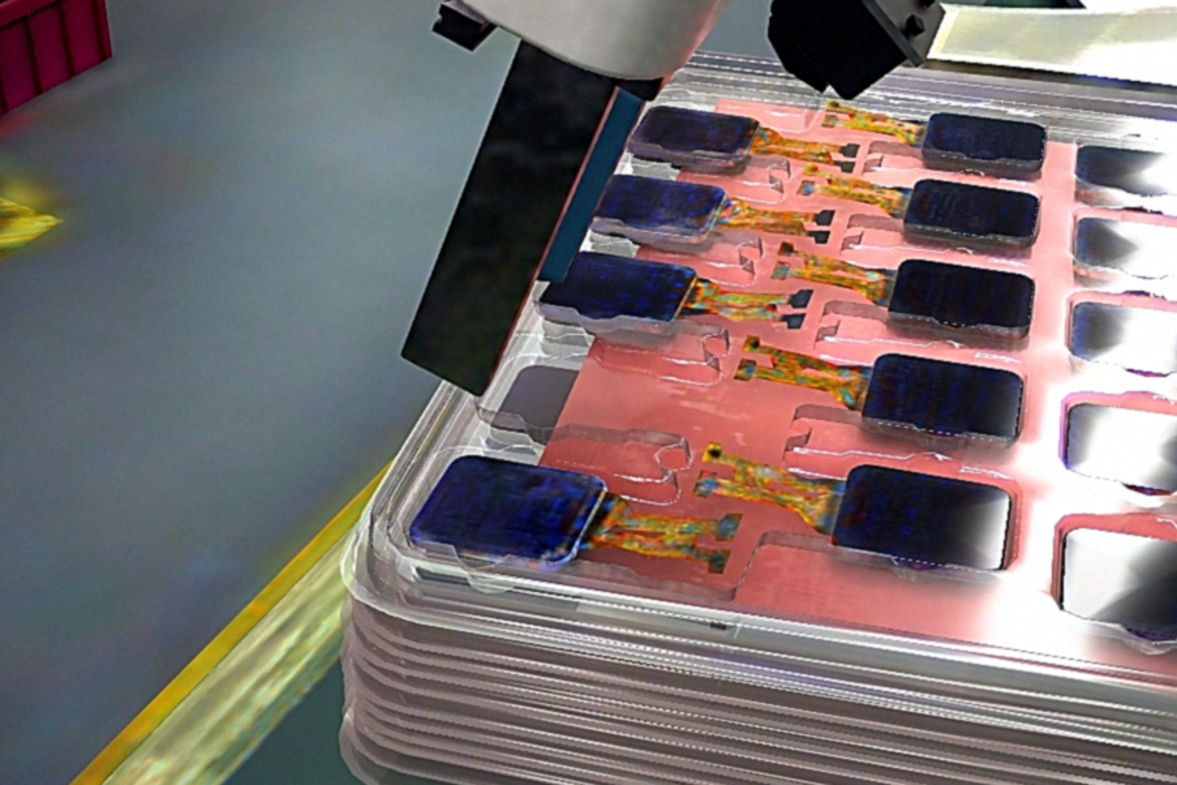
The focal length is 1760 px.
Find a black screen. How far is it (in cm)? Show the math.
Location: (936, 402)
Edges: (737, 368), (1020, 410)
Size in pixels = √((1020 − 737)² + (410 − 368)²) = 286 px
Actual size ≈ 7.1 cm
Distance = focal length × actual size ÷ size in pixels = 1760 × 7.1 ÷ 286 = 43.7 cm
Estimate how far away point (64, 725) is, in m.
1.469
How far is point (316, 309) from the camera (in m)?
2.042
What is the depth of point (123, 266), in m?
2.110
